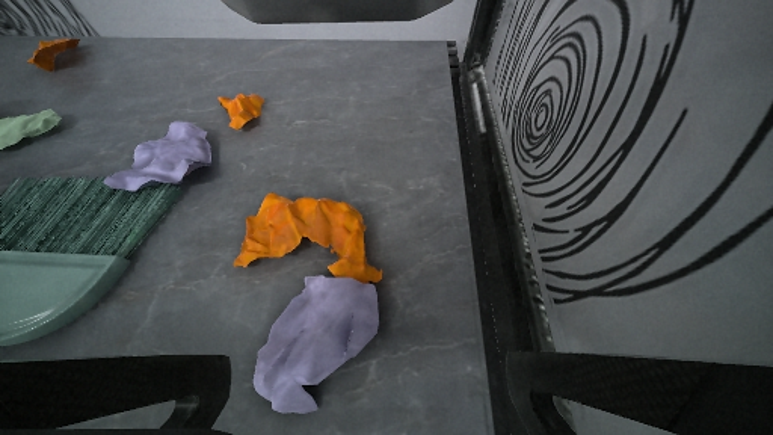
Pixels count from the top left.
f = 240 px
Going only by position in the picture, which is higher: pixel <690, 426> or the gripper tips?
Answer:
the gripper tips
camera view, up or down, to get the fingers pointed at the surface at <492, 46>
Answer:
up
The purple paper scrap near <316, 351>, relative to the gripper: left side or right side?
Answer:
left
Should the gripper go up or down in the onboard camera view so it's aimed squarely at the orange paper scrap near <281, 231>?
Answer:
up
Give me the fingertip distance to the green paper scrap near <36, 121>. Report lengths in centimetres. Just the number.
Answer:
38.9
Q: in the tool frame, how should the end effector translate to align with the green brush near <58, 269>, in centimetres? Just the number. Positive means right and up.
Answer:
(-19.6, +3.1)
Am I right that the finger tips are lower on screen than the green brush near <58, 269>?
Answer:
yes
